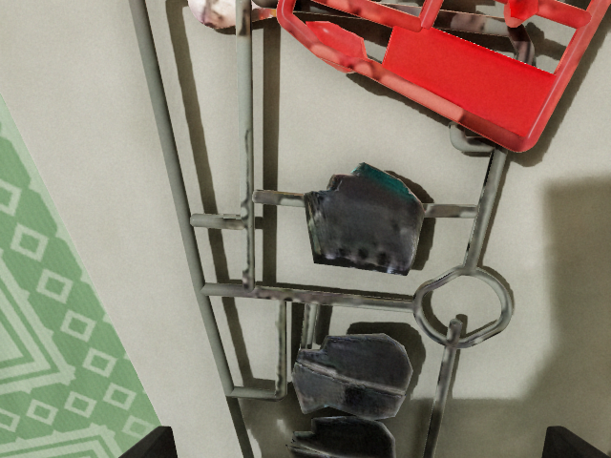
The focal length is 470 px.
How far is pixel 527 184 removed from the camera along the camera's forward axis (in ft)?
0.338

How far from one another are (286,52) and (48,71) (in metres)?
0.050

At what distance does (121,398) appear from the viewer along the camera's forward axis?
1.462ft

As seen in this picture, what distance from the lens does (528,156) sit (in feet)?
0.330

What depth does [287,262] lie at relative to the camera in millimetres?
114

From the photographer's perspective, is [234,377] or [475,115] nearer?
[475,115]

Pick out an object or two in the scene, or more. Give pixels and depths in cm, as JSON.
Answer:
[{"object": "dark grey parts runner", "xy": [369, 382], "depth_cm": 11.0}, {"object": "red parts runner", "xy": [430, 74], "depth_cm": 7.7}]

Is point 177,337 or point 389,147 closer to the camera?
point 389,147

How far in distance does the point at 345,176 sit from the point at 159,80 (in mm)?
39

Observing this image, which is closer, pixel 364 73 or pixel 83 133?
pixel 364 73

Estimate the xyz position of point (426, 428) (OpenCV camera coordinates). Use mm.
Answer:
(35, 57, 135)

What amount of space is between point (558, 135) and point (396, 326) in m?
0.058

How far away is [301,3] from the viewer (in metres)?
0.081

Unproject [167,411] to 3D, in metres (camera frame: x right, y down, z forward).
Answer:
(-0.040, 0.053, 0.136)

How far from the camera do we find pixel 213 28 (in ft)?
0.294

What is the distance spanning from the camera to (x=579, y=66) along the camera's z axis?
92 mm

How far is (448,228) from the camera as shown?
0.355ft
